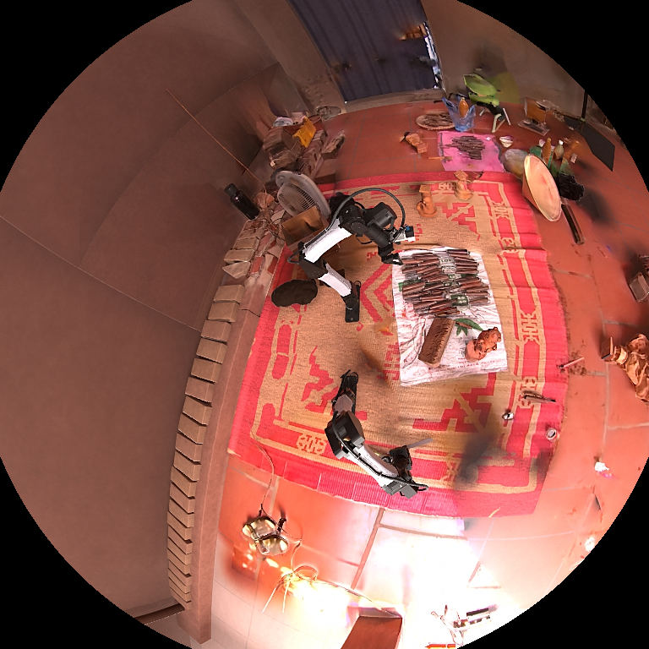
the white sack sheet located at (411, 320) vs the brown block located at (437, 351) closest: brown block
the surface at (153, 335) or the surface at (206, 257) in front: surface at (153, 335)
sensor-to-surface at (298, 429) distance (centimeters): 106.4
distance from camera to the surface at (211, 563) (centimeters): 88.7
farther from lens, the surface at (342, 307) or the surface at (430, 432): surface at (342, 307)
